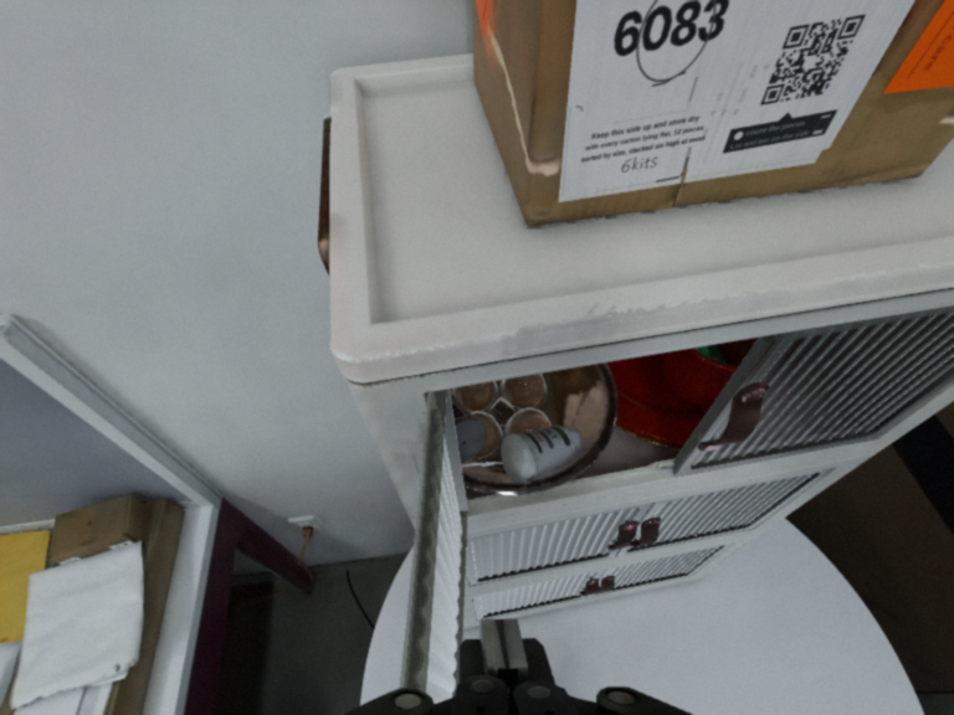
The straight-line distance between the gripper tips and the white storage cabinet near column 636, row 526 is 0.42 meters.
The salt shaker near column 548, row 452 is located 0.25 meters from the end effector's fingertips.
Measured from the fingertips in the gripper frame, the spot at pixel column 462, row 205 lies 0.02 meters to the left, 0.20 meters up and 0.12 meters forward.
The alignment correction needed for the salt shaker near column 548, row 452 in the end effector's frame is 0.05 meters to the right and 0.05 meters up.
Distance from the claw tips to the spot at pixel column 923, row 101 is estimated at 0.34 meters.
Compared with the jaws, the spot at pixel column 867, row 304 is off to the right.
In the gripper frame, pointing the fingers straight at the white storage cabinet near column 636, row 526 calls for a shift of 0.16 meters to the right and 0.04 meters down.
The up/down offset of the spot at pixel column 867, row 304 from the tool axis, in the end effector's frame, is 0.13 meters up.
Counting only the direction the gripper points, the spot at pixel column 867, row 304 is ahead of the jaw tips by 0.09 meters.
